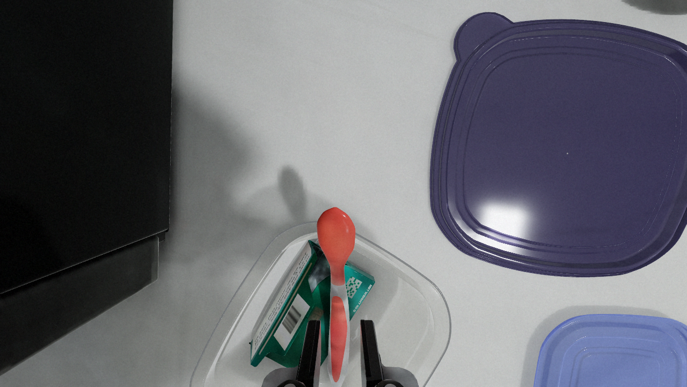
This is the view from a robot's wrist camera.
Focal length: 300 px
From where this photo was taken, how far away is the spot at pixel x=275, y=178?
a: 22.9 cm b: 2.3 cm c: 10.6 cm d: 4.9 cm
-> a: 22.9 cm
Checking: how far is the flat purple slab near x=522, y=210 from my camera right now?
a: 9.8 cm b: 2.1 cm c: 4.6 cm d: 21.3 cm
-> d: 21.3 cm
How much distance separates the camera from the spot at pixel x=80, y=382?
a: 12.9 cm b: 26.1 cm c: 6.4 cm
-> b: 26.1 cm
camera-to-spot at pixel x=181, y=19 minus camera-to-spot at pixel x=38, y=139?
a: 4.7 cm b: 8.9 cm c: 17.0 cm
-> b: 8.9 cm
Going by depth from the camera, is the spoon near x=340, y=231 the nearer one relative to the spot at pixel x=306, y=269?
a: Yes b: No
-> a: Yes
Say how far the flat purple slab near x=522, y=210 is from the spot at pixel x=80, y=382.
a: 67.1 cm b: 12.9 cm c: 22.4 cm d: 38.7 cm
-> d: 38.7 cm
